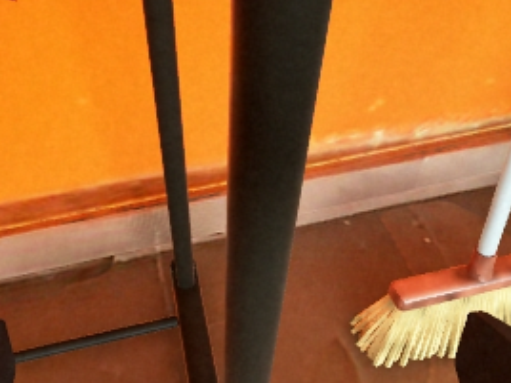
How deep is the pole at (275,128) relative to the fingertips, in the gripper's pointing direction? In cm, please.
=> 4.9 cm
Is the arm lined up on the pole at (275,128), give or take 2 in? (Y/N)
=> Y
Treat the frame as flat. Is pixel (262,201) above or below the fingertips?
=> above
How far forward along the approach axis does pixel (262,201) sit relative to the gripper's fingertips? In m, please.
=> 0.058 m
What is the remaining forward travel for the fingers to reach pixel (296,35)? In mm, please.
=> 41 mm
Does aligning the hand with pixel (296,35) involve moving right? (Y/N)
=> Y
